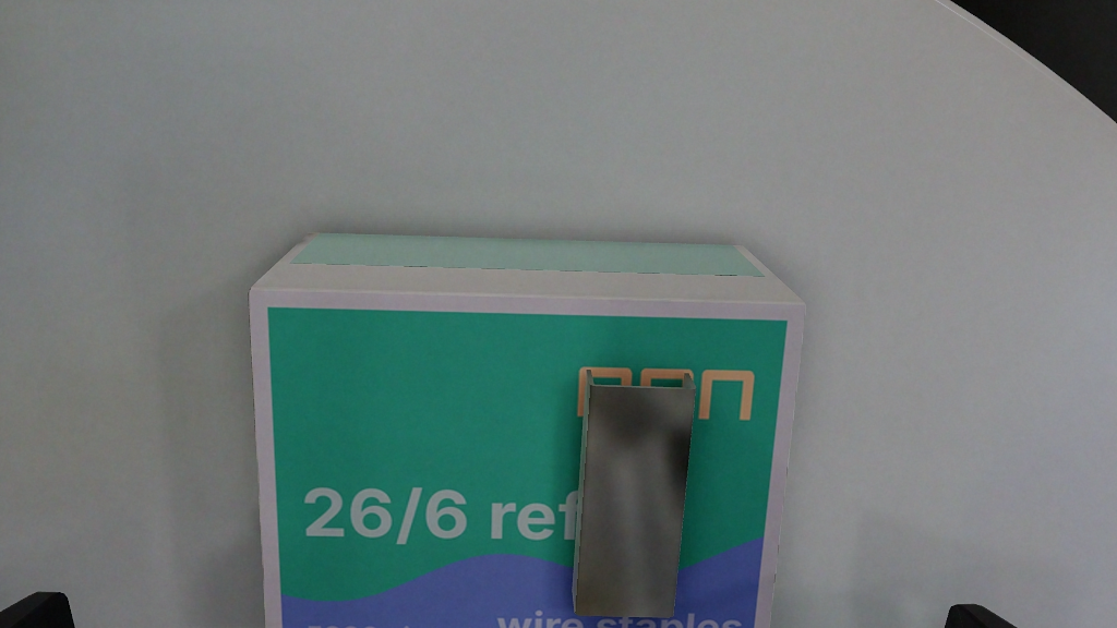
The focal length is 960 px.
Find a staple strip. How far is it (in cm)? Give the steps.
Location: (635, 429)
Opposite edges: (578, 490), (684, 497)
Apparent size = sqrt((684 - 578)^2 + (497 - 490)^2) = 106 px
Physical size ≈ 1.3 cm
Distance from the camera = focal length * physical size / apparent size = 960 * 1.3 / 106 = 11.8 cm
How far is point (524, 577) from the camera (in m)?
0.122
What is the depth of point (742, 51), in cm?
13.8
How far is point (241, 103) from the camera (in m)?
0.137
